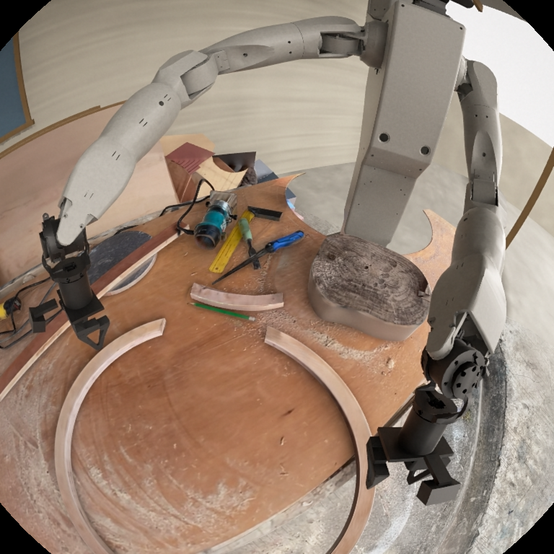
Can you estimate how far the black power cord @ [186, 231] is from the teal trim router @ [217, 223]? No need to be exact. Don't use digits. four inches
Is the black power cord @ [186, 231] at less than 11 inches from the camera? no
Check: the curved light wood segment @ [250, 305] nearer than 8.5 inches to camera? no
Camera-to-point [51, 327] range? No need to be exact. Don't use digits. seventeen inches
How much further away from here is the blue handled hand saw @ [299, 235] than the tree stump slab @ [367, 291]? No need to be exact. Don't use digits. seven inches
